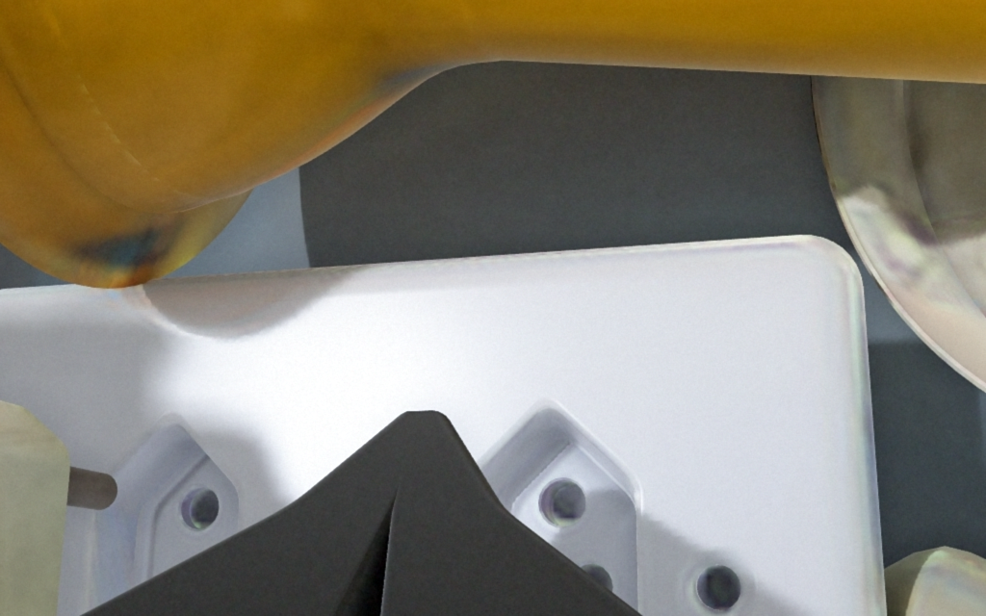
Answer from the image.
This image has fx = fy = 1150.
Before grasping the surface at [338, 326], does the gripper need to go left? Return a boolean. True
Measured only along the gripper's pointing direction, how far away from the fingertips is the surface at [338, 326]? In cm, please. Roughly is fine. Roughly 3 centimeters ahead of the tips.
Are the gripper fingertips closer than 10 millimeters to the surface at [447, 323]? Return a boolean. False
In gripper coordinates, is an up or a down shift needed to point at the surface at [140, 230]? Go up.
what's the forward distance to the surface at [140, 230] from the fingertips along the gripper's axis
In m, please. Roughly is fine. About 0.03 meters along the axis.
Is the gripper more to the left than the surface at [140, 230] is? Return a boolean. False
